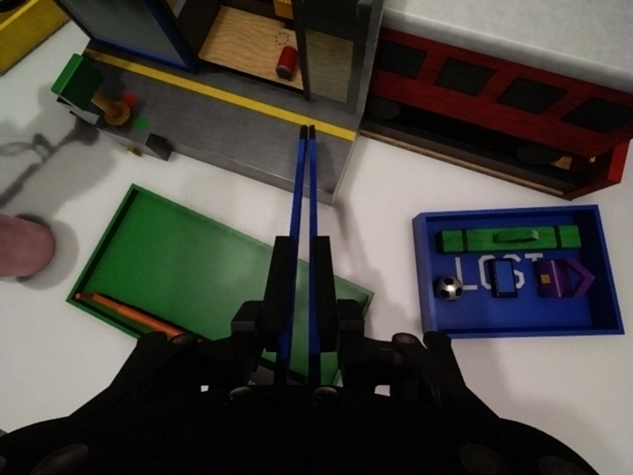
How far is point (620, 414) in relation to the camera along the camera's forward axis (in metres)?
0.230

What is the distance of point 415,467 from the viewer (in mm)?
39

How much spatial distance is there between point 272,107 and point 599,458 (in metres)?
0.399

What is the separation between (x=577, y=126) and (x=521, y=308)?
147mm

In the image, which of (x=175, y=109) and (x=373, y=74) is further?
(x=175, y=109)

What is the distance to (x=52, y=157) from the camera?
29.5 cm

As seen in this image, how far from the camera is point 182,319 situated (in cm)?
25.6

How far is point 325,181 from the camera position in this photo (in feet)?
0.778

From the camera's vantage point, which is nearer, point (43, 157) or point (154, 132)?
point (154, 132)

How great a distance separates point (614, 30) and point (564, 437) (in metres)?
0.288

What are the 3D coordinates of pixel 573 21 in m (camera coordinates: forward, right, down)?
(0.148, 0.136, -0.115)

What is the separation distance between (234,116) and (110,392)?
0.241m

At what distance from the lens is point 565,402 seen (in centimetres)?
23.3

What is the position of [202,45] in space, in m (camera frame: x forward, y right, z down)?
(0.303, -0.124, -0.208)

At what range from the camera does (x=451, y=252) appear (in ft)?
0.784

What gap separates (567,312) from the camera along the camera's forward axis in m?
0.240

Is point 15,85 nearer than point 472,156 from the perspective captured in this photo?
No

